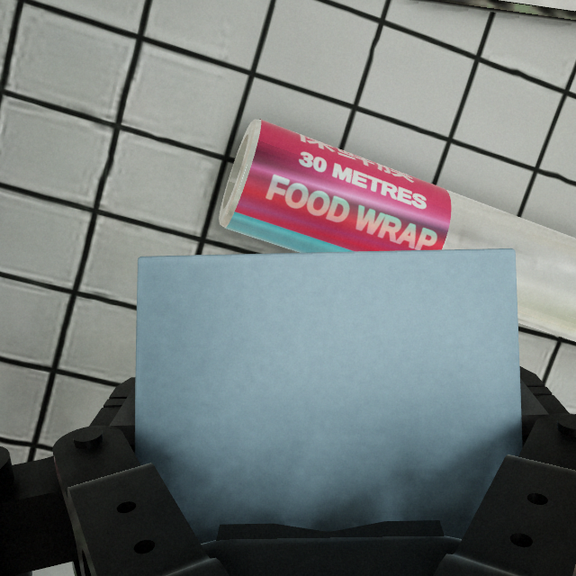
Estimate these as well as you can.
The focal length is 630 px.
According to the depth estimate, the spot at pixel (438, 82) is 28.8 centimetres from the camera.
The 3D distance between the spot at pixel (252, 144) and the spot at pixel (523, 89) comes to 14.1 centimetres.
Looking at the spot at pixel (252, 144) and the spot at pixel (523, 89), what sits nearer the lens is the spot at pixel (252, 144).
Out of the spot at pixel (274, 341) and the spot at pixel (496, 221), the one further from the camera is the spot at pixel (496, 221).
